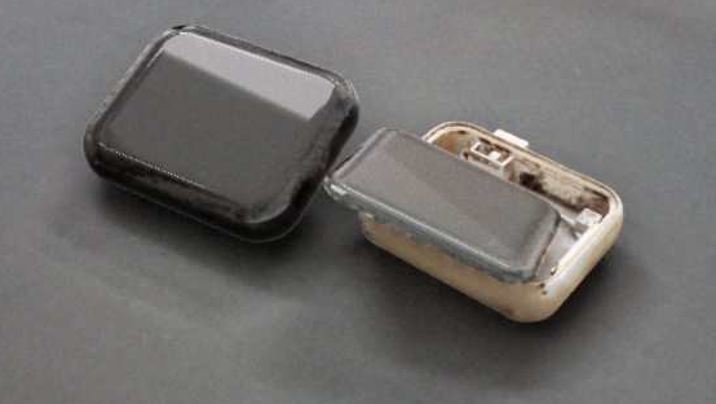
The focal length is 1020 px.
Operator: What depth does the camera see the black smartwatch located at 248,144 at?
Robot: 179 mm
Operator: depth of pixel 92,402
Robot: 154 mm
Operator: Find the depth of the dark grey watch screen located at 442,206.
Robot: 168 mm
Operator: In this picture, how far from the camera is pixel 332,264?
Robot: 179 mm
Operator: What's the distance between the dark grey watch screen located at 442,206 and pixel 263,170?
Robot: 32 mm
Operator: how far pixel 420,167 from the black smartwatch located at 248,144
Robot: 30 mm
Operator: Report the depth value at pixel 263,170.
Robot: 176 mm
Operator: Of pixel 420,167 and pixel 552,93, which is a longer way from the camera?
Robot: pixel 552,93
